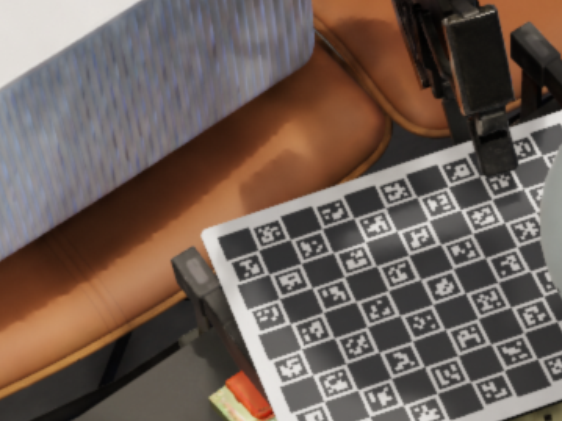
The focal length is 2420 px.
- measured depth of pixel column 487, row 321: 4.5ft
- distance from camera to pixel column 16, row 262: 5.2ft
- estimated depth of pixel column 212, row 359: 4.7ft
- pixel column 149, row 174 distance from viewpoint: 5.3ft
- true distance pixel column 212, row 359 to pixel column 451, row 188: 0.6ft
